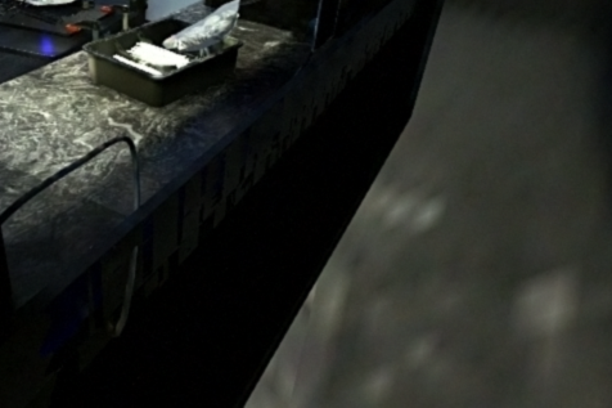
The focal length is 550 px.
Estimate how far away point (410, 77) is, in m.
2.818
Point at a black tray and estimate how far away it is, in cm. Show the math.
Pixel: (225, 59)
Opposite edges: (98, 83), (238, 39)
Apparent size = √((238 − 98)² + (83 − 39)²) = 147 px
Actual size ≈ 34.8 cm
Depth = focal length × actual size ÷ apparent size = 550 × 34.8 ÷ 147 = 130.2 cm
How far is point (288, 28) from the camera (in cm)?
166.5
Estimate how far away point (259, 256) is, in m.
1.205
